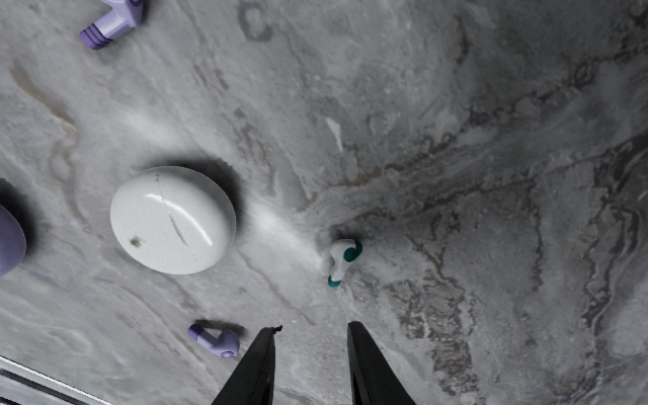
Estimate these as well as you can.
what depth is the spot at pixel (213,154) at
Use cm. Roughly is fine. Digits only.
=> 11
How far apart are the spot at pixel (227,258) and the spot at pixel (263,128) in real space, point to point? Use cm. Roughly is fine. Digits only.
=> 7
Quick one: depth of the spot at pixel (227,258)? Use cm. Roughly is fine. Digits only.
=> 13
